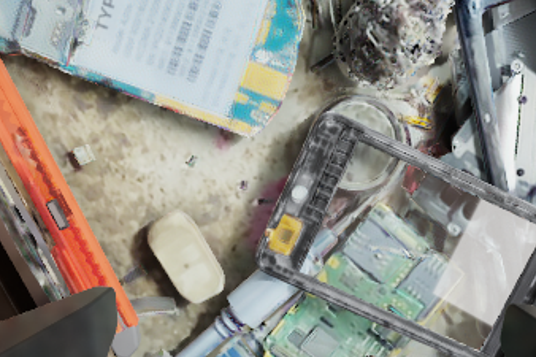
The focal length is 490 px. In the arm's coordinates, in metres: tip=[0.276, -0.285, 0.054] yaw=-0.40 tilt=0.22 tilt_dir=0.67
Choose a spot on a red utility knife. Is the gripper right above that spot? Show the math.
Red utility knife: pixel (26, 137)
Going straight down, the gripper lands at: (276, 255)
Gap right in the picture: about -0.090 m
Gap up in the picture: about 0.040 m
Picture right, in the arm's axes = (cos(yaw), sin(yaw)) = (cos(-0.40), sin(-0.40)) = (0.921, -0.389)
Picture up, in the arm's axes = (-sin(yaw), cos(yaw)) = (0.389, 0.921)
Move = gap right * picture right + gap up * picture up = -0.090 * (0.921, -0.389) + 0.040 * (0.389, 0.921) = (-0.067, 0.072) m
New position = tip + move = (0.276, -0.285) + (-0.067, 0.072) = (0.209, -0.213) m
Length of the move = sqrt((-0.067)^2 + 0.072^2) = 0.098 m
Lined up (within 0.02 m)? 0.098 >= 0.02, so no
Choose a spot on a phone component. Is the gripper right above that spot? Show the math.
Phone component: pixel (210, 48)
Going straight down, the gripper lands at: (276, 255)
Gap right in the picture: about -0.026 m
Gap up in the picture: about 0.075 m
Picture right, in the arm's axes = (cos(yaw), sin(yaw)) = (cos(-0.40), sin(-0.40)) = (0.921, -0.389)
Picture up, in the arm's axes = (-sin(yaw), cos(yaw)) = (0.389, 0.921)
Move = gap right * picture right + gap up * picture up = -0.026 * (0.921, -0.389) + 0.075 * (0.389, 0.921) = (0.005, 0.079) m
New position = tip + move = (0.276, -0.285) + (0.005, 0.079) = (0.281, -0.206) m
Length of the move = sqrt(0.005^2 + 0.079^2) = 0.079 m
Lined up (within 0.02 m)? 0.079 >= 0.02, so no
